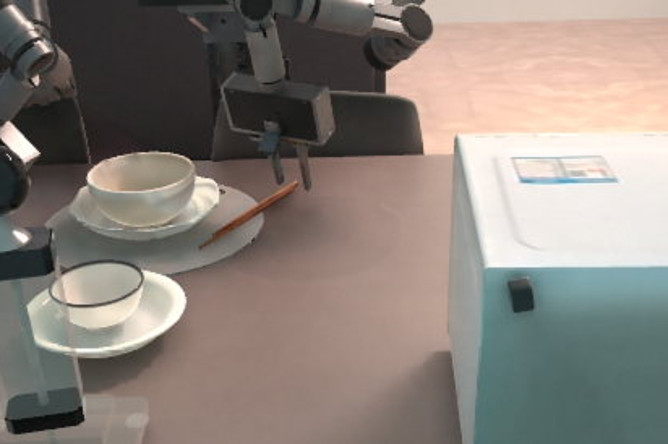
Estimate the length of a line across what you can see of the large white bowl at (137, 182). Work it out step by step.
Real span ~ 14.8 cm
Opposite edges: (89, 191), (192, 191)
Span in the image = 192 - 89 = 103 px
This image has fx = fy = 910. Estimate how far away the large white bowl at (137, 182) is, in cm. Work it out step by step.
Depth = focal length * real span / span in the image = 910 * 14.8 / 103 = 130.8 cm
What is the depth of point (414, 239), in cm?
135.2
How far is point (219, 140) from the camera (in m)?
1.63
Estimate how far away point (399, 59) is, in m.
1.43
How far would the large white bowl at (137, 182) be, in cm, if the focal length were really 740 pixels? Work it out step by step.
Depth = focal length * real span / span in the image = 740 * 14.8 / 103 = 106.3 cm
